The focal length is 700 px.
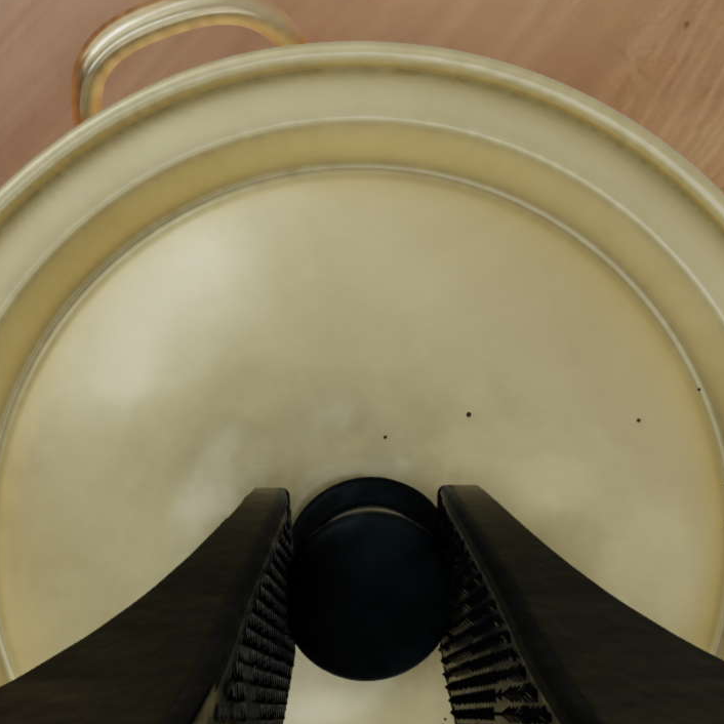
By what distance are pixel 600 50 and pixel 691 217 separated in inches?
5.21

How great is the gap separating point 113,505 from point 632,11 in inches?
8.52

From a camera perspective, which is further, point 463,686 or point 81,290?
point 81,290

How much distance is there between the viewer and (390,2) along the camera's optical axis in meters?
0.224

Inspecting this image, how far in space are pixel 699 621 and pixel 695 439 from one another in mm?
32

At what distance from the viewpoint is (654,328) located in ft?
0.410

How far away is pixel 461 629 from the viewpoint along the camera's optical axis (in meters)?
0.084

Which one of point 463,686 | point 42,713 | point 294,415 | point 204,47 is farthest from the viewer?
point 204,47

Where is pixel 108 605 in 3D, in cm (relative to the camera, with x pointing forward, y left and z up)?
(11.5, 4.2, -4.0)

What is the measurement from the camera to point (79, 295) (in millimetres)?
122

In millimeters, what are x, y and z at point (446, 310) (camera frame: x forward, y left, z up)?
(117, -14, 9)

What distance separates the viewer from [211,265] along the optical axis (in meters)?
0.119

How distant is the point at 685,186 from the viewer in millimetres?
116

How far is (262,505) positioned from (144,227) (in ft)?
0.192

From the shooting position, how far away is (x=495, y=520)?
83mm

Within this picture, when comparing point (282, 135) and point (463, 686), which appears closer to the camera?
point (463, 686)

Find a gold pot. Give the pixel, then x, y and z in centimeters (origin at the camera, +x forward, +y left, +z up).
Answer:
[204, 11], at (13.2, 3.0, 6.6)

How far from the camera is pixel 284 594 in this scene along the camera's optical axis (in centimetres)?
8.9
